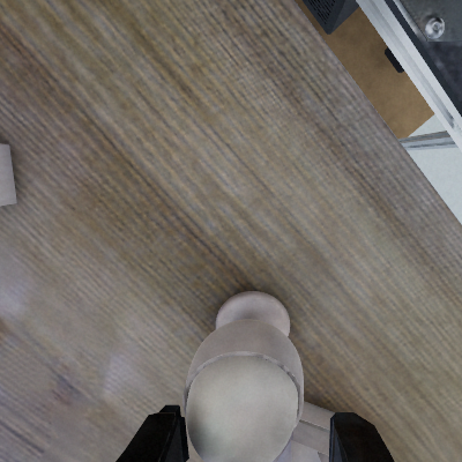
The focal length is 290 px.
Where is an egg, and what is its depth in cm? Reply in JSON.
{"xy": [258, 425], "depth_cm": 9.4}
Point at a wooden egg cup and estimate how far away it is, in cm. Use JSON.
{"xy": [241, 325], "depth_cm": 12.4}
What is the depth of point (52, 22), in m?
0.134
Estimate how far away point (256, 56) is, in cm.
13.8
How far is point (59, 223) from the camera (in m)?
0.156
